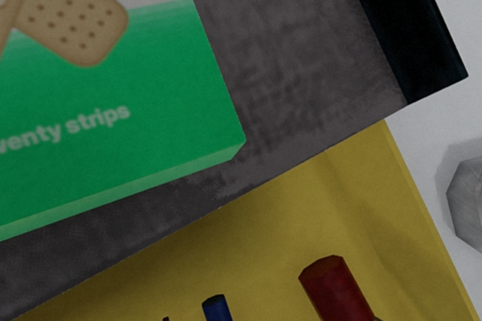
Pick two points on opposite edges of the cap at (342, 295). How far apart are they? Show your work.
True span ~ 2.3 cm
Edges: (315, 311), (359, 287)
Span in the image = sqrt((359 - 315)**2 + (311 - 287)**2) = 50 px
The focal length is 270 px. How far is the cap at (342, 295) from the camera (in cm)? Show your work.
Distance from the camera = focal length * true span / span in the image = 270 * 2.3 / 50 = 12.4 cm
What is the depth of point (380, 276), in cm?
15.5
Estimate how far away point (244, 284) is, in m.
0.137
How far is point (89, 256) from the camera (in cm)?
6.9
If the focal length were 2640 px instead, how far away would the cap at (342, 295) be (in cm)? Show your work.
Distance from the camera = focal length * true span / span in the image = 2640 * 2.3 / 50 = 121.4 cm
